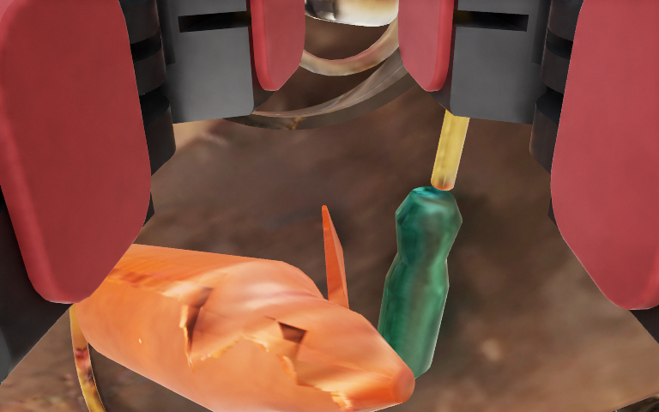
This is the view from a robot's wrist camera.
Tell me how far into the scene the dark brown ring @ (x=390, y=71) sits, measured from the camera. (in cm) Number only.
20.5
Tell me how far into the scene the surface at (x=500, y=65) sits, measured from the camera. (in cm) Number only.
11.9
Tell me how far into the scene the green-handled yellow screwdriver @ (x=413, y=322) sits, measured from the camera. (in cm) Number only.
24.1
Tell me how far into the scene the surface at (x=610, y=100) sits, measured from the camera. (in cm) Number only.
7.0
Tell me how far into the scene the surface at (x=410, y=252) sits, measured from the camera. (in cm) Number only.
23.0
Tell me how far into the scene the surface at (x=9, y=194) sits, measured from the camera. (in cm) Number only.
6.2
